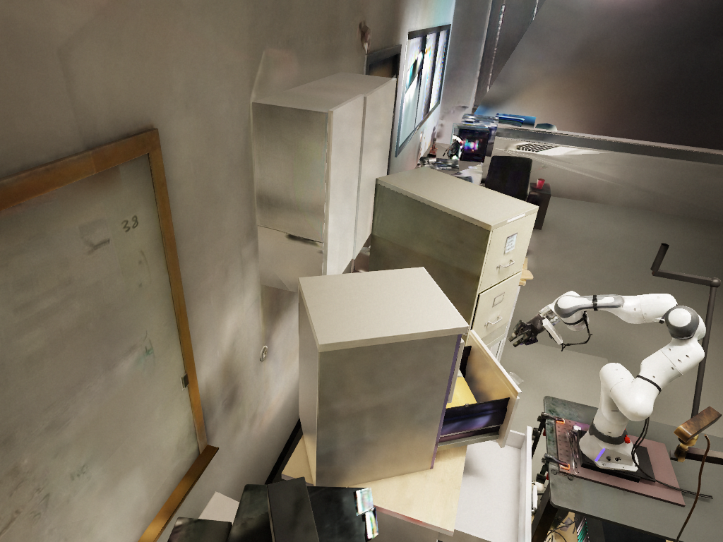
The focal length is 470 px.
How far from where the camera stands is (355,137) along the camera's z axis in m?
1.876

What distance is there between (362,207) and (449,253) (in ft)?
1.504

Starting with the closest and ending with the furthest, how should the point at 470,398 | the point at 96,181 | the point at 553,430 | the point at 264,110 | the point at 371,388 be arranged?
1. the point at 96,181
2. the point at 371,388
3. the point at 264,110
4. the point at 470,398
5. the point at 553,430

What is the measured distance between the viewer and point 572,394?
345.9 centimetres

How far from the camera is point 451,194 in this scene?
2217 mm

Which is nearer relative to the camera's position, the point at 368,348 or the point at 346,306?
the point at 368,348

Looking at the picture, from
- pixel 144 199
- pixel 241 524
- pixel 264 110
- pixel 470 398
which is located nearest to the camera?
pixel 144 199

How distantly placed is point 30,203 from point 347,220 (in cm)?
127.3

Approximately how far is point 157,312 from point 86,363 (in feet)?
0.838

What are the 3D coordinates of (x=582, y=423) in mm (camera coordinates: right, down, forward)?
(994, 689, 2098)

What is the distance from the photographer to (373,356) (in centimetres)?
141.0

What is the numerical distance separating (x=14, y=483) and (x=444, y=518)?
4.173 ft

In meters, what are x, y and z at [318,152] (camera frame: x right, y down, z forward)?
(-0.151, -0.417, 1.641)

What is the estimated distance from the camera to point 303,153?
165.9 centimetres

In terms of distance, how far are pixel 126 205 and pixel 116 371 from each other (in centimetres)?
43.3

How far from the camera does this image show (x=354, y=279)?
1654 millimetres

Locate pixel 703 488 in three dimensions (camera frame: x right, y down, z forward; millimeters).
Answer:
(1363, 868, 1856)

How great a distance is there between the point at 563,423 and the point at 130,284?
1.858 metres

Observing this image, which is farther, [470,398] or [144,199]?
[470,398]

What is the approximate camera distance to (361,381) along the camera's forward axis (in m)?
1.451

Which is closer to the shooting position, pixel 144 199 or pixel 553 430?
pixel 144 199

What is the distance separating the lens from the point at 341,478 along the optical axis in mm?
1666

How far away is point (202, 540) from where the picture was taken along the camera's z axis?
1292 mm
